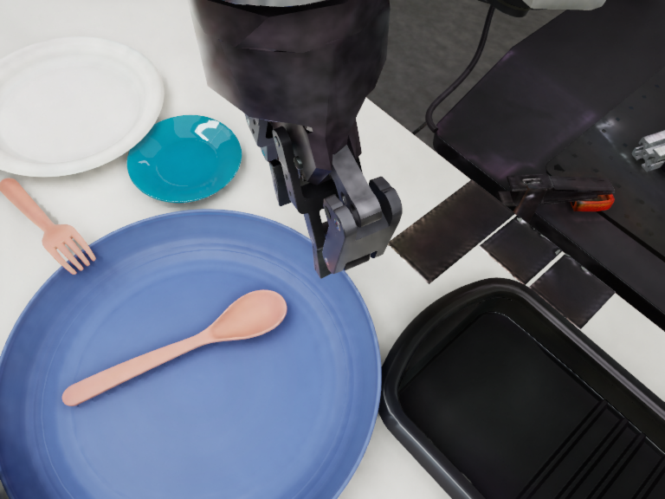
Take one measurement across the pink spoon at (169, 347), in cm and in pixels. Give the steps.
Real size ≈ 16.1 cm
Opposite edges: (65, 389), (285, 301)
Size in pixels = √((285 − 65)² + (389 − 301)²) = 237 px
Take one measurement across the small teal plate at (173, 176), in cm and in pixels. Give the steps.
Real size ≈ 9.9 cm
Opposite edges: (127, 158), (241, 158)
Size in pixels = 241 − 127 = 114 px
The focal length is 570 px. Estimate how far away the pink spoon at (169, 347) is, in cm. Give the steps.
Distance = focal length × real size ÷ size in pixels = 570 × 16.1 ÷ 237 = 38.7 cm
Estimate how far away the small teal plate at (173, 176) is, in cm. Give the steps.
Distance = focal length × real size ÷ size in pixels = 570 × 9.9 ÷ 114 = 49.5 cm
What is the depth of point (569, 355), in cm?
41.3
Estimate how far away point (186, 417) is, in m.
0.383
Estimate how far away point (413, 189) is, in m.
0.504
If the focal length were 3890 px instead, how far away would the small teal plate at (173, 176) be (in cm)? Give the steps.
Distance = focal length × real size ÷ size in pixels = 3890 × 9.9 ÷ 114 = 337.8 cm
